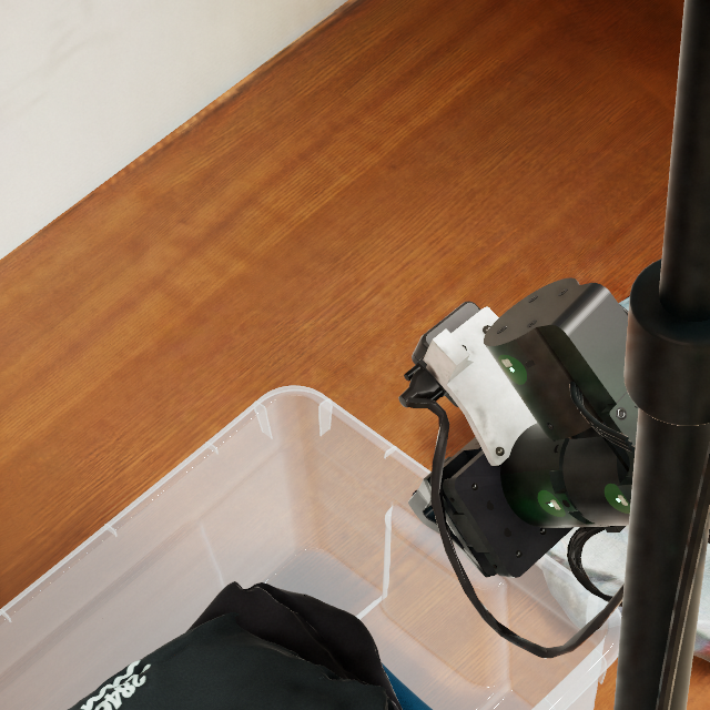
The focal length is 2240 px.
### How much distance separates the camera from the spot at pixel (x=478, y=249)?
approx. 1.60 m

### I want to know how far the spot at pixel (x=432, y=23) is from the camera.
approx. 1.77 m

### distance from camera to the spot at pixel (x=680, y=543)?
approx. 0.65 m

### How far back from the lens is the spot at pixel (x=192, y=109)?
approx. 1.71 m

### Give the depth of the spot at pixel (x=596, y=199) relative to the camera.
approx. 1.63 m

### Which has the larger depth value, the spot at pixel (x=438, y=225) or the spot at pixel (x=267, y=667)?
the spot at pixel (x=438, y=225)

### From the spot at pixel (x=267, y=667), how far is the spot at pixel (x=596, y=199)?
approx. 0.52 m

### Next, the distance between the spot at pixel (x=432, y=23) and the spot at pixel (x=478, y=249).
approx. 0.25 m

